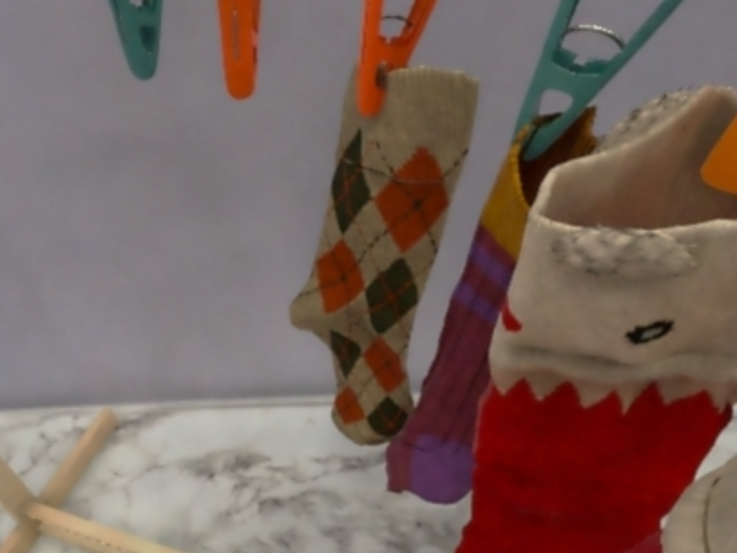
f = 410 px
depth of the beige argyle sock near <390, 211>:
235 millimetres
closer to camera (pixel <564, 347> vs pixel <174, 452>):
Pixel <564, 347>
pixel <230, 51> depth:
204 millimetres
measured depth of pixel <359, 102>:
216 millimetres
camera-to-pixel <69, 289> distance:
341 millimetres
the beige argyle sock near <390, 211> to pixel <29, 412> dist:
513 millimetres
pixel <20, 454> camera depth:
350 millimetres
